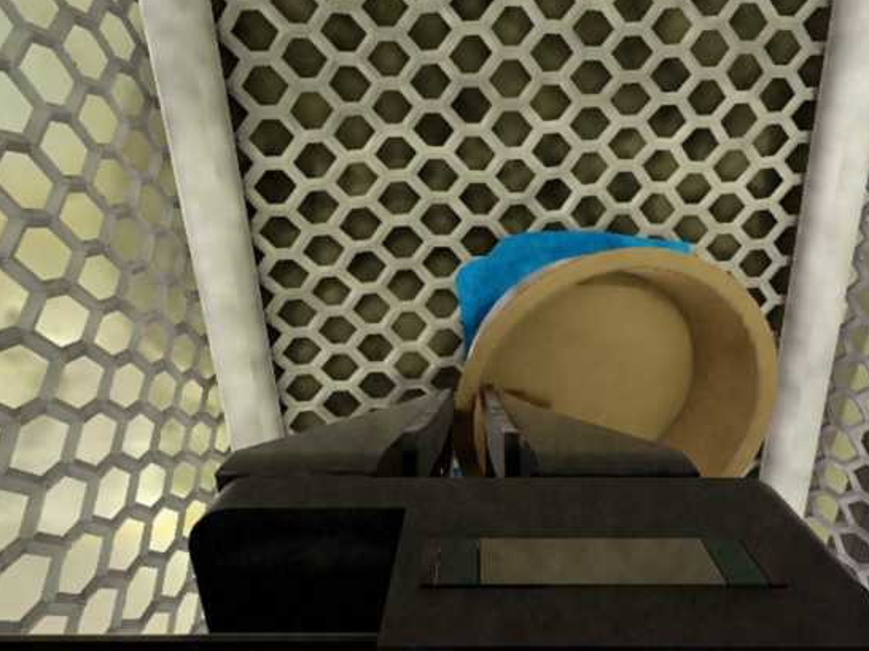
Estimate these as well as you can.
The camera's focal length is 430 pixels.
The Euclidean distance from the gripper fingertips to the mesh container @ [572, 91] is 0.16m.
